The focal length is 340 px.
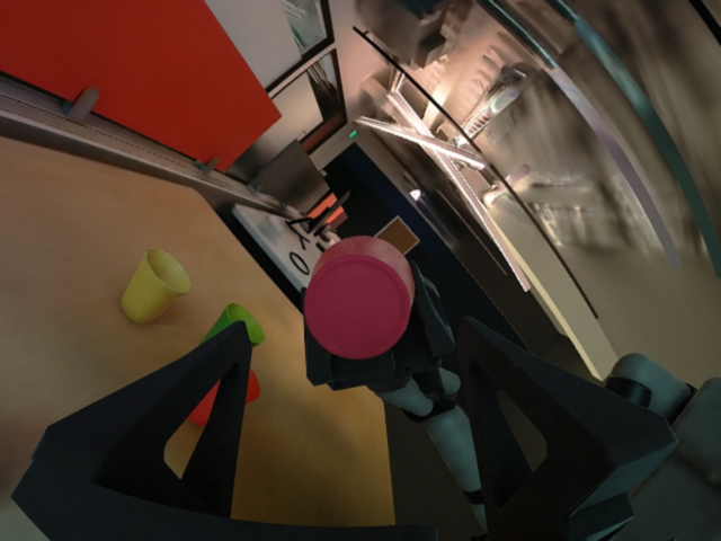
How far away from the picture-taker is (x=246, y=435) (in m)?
0.41

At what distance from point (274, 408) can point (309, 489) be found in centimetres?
15.1

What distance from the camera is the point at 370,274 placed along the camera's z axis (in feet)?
0.55

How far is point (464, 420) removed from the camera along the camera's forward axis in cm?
39.6

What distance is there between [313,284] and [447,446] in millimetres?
334

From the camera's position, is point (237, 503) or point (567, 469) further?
point (237, 503)

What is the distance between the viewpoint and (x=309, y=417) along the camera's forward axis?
0.59m

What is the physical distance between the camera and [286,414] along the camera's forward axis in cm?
53.9

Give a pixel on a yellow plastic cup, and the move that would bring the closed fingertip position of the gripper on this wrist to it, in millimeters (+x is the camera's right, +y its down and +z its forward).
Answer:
(162,269), offset (-272, -23, 305)

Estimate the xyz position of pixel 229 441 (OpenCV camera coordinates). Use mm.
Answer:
(-40, 51, 89)

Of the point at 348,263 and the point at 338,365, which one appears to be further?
the point at 338,365

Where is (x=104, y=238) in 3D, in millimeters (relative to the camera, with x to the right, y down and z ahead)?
(-396, -50, 425)

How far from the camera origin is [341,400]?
0.79 m

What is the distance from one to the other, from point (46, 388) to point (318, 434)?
46.4 cm

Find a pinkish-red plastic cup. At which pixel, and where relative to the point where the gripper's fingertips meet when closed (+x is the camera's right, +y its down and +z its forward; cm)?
[379, 286], offset (1.1, -1.4, 5.1)

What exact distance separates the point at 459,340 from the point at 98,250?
50.3 cm

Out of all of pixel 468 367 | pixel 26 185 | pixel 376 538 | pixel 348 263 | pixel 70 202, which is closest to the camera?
pixel 376 538

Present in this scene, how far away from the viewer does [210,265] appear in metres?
0.72

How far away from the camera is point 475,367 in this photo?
10.3 cm
